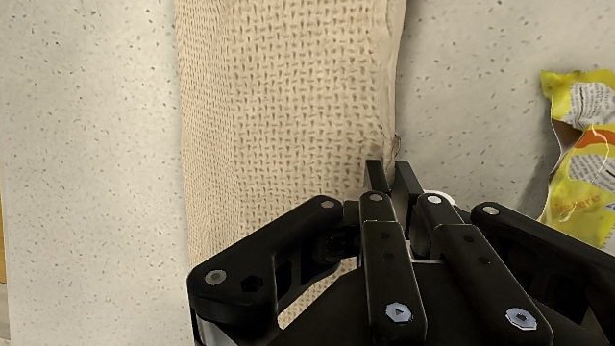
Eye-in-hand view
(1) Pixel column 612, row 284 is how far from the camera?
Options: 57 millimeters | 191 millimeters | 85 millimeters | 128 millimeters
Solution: 85 millimeters
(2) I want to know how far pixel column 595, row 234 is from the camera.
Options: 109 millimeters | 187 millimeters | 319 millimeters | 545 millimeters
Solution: 187 millimeters
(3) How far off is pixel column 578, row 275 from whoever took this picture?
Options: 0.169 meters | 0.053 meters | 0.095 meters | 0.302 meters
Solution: 0.095 meters
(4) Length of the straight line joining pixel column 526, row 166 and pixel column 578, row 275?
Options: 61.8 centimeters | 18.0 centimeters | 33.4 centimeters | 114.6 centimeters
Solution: 18.0 centimeters
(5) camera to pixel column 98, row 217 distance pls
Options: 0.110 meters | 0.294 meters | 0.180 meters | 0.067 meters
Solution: 0.294 meters
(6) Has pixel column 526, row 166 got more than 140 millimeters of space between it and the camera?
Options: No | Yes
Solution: Yes
